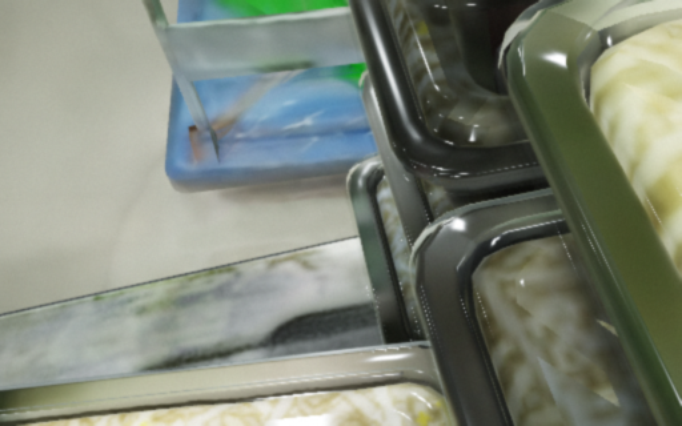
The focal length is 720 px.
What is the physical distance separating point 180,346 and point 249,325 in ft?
0.15

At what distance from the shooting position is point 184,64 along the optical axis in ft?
3.97

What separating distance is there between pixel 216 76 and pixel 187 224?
38.3 cm

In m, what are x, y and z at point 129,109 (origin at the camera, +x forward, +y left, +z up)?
(1.740, 0.514, 0.251)

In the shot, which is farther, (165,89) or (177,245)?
(165,89)

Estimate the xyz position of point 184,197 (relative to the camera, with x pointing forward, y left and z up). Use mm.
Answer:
(1546, 338, 33)

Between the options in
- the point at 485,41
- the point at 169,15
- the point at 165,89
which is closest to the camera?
the point at 485,41

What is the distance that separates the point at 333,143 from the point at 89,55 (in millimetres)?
865

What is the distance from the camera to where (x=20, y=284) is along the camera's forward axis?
56.89 inches

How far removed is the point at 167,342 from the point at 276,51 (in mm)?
829

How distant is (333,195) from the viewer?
59.44 inches

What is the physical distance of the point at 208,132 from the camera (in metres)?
1.35

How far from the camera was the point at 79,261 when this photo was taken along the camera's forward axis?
4.810ft

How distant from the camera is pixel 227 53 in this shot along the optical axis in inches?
47.07

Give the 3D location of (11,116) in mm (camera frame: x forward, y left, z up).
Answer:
(1767, 815, 239)

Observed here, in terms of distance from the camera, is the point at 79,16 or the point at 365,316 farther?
the point at 79,16

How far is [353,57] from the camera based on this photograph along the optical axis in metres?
1.22

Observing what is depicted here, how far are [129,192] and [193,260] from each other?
25.5cm

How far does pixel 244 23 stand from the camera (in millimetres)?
1142

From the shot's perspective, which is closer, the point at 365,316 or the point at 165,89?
the point at 365,316

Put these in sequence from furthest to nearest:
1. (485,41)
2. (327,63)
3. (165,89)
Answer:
(165,89) → (327,63) → (485,41)

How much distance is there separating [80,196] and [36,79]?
1.515 feet

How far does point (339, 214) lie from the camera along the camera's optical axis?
147.5 centimetres
